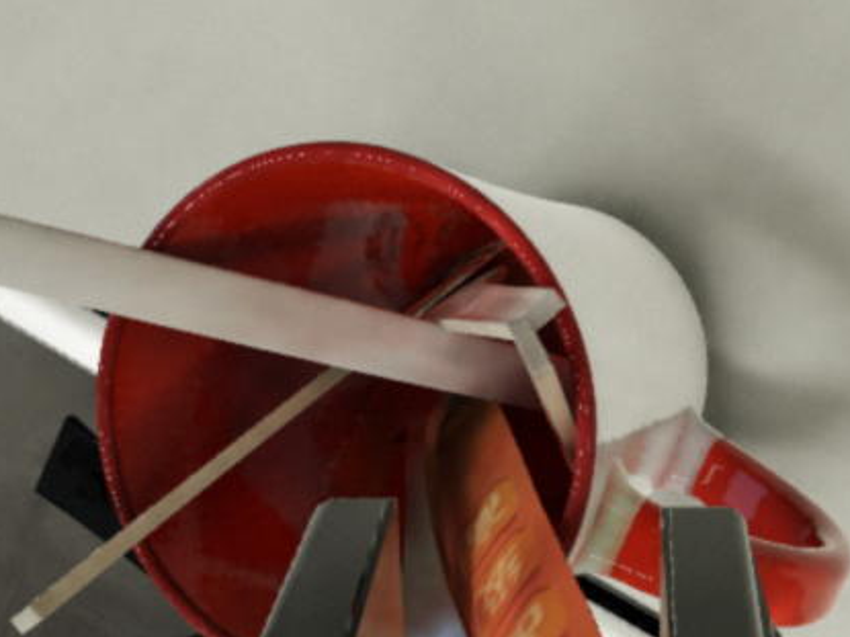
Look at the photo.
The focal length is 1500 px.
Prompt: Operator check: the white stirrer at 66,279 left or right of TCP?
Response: left

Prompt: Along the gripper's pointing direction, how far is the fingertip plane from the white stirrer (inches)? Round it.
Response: 4 in

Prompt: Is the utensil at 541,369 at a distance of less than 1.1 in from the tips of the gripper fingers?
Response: no

